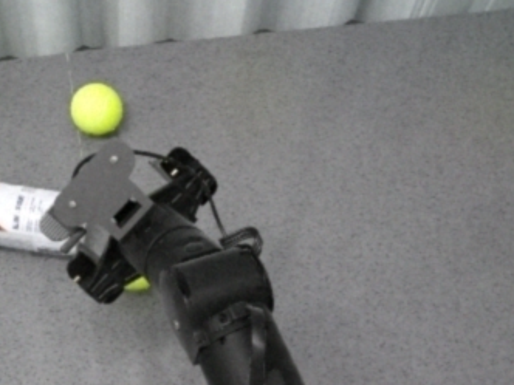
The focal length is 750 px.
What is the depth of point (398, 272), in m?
0.927
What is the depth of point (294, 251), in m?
0.935
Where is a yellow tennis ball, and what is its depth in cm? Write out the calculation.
Position in the image: (98, 109)
Edge pixels: (96, 83), (96, 135)
Size in the image = 135 - 83 = 52 px
True size ~ 6.6 cm
Distance = focal length * true size / size in the image = 750 * 6.6 / 52 = 95.2 cm
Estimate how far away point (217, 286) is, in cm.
47.7
